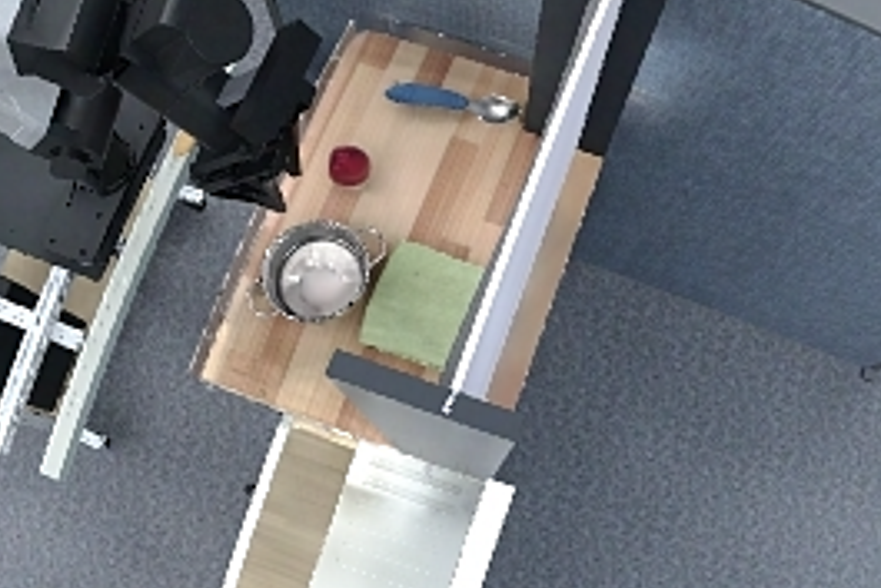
What is the depth value of the blue spoon?
The estimated depth of the blue spoon from the camera is 0.81 meters.
how wide the silver pot is?
The real-world width of the silver pot is close to 0.10 meters.
Could you work out the distance between the silver pot at (x=314, y=267) and the blue spoon at (x=497, y=114)?
The Euclidean distance from the silver pot at (x=314, y=267) to the blue spoon at (x=497, y=114) measures 0.24 meters.
How far off is the silver pot from whoever took this picture?
The z-distance from the camera to the silver pot is 0.76 meters.
